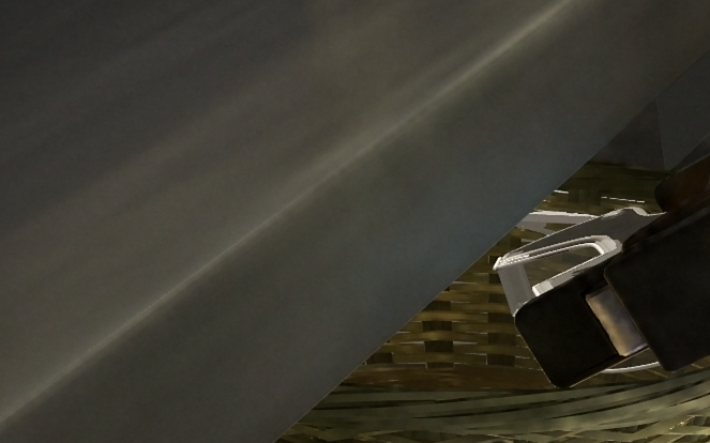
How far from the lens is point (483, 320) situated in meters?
0.70

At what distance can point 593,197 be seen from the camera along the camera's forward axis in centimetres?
68.4

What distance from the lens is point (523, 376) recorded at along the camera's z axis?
691mm

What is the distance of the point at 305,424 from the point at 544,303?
0.06 meters

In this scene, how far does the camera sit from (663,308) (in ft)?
1.64

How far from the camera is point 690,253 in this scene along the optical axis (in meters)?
0.49

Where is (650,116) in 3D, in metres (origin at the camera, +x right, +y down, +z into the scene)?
(0.120, -0.043, 0.965)

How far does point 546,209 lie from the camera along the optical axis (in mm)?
692

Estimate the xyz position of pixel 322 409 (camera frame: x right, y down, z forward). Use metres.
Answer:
(-0.007, 0.043, 0.550)

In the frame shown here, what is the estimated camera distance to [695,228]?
1.602ft

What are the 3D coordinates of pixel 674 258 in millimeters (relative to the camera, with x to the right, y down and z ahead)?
(66, 8, 494)

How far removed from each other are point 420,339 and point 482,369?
0.02 metres

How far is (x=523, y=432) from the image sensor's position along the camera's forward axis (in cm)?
54.1

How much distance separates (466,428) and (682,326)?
67 mm

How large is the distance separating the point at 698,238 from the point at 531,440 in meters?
0.08

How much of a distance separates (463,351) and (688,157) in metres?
0.21

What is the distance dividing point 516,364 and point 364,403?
15.9cm

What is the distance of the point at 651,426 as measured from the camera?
54.7cm
